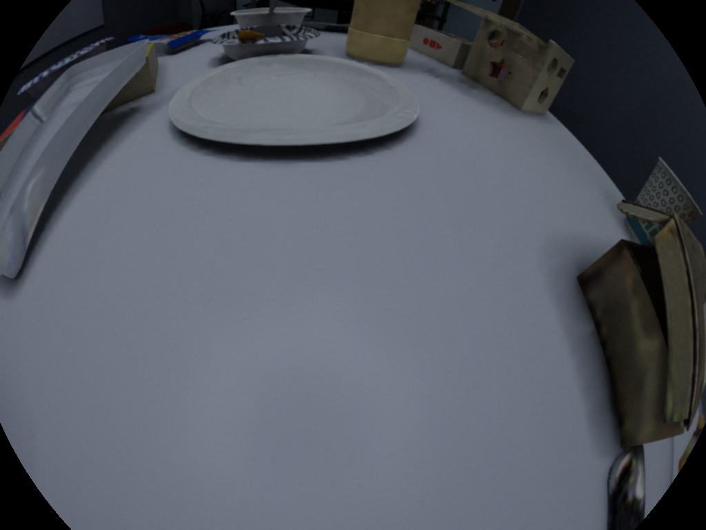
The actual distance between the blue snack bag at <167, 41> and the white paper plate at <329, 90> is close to 15.8 inches.
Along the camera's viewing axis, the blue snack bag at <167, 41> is 10.8 inches out.
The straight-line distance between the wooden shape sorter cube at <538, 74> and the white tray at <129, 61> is 20.2 inches.
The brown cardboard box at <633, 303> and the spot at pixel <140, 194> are 11.5 inches apart.
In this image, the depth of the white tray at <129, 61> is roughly 4.7 inches.
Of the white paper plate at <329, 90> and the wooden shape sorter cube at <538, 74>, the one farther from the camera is the wooden shape sorter cube.
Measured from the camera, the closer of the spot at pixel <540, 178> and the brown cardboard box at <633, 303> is the brown cardboard box at <633, 303>.
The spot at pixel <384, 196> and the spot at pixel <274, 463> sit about 5.2 inches from each other.
